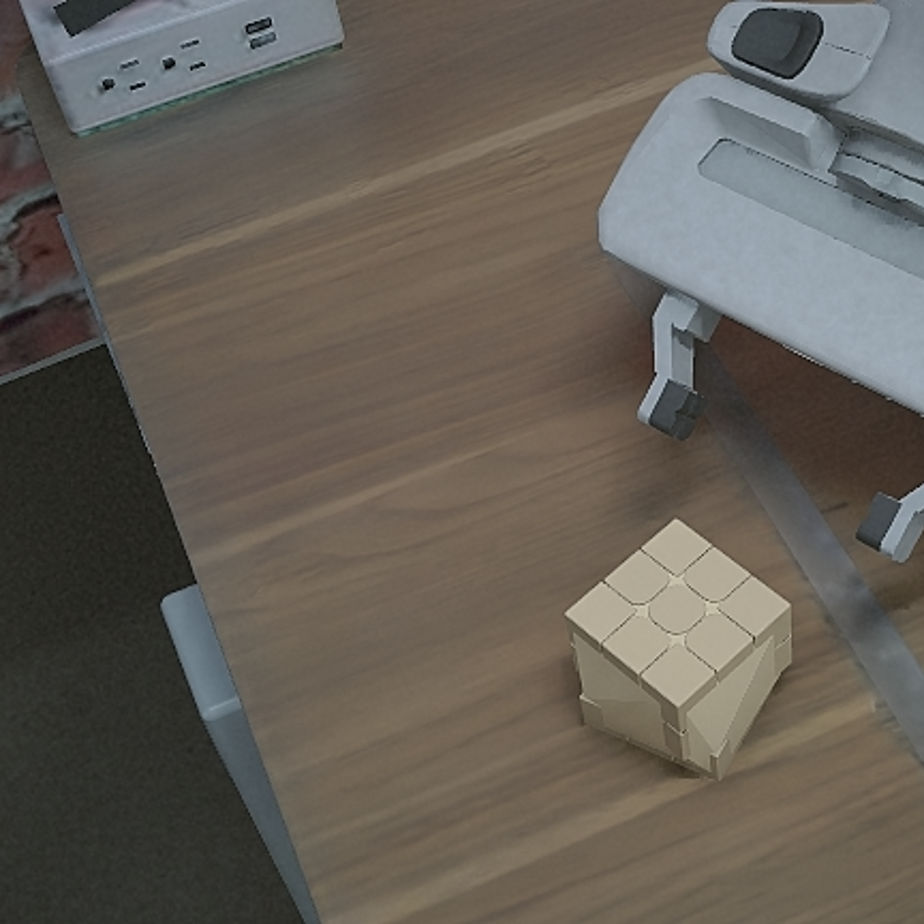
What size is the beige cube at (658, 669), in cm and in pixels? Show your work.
True size ≈ 7.6 cm
Opposite edges: (618, 737), (725, 556)
Size in pixels = √((725 − 618)² + (737 − 556)²) = 210 px
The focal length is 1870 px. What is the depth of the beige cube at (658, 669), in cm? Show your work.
Depth = focal length × true size / size in pixels = 1870 × 7.6 / 210 = 67.7 cm
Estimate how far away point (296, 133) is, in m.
0.887
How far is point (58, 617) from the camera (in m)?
1.803
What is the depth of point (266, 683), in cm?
69.6
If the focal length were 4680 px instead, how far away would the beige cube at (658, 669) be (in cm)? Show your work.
Depth = focal length × true size / size in pixels = 4680 × 7.6 / 210 = 169.4 cm
